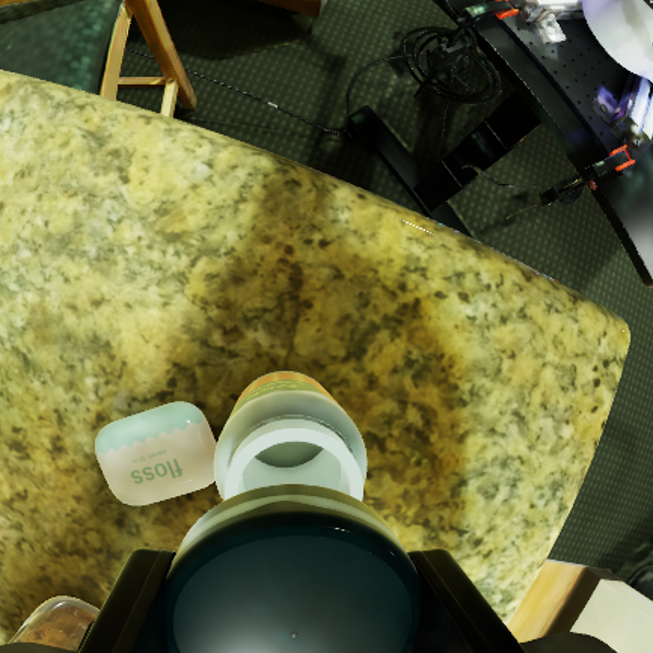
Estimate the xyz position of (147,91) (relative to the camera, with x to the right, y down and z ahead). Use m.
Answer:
(-0.534, -0.712, 1.143)

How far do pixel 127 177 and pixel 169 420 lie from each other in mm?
128

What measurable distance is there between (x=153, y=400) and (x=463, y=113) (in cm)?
136.9

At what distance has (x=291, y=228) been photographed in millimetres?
220

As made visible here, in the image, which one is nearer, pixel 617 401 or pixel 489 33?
pixel 489 33

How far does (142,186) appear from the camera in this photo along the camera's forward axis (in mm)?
211

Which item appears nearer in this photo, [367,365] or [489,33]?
[367,365]

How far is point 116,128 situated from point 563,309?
10.81 inches

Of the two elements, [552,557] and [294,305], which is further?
[552,557]

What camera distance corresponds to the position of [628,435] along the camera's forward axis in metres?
1.328

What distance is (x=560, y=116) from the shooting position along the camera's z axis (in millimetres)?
488

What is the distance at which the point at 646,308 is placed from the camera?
134.1 cm

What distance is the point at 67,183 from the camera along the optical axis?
206 mm

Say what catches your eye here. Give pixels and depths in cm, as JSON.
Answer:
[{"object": "wooden chair", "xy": [12, 27], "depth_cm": 49.4}, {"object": "small rounded container", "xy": [174, 441], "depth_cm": 19.1}]

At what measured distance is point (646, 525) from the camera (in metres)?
1.349

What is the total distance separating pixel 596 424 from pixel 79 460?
0.986ft

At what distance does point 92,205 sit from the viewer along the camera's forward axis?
208 mm

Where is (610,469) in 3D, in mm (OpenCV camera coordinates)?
(1009, 520, 1319)
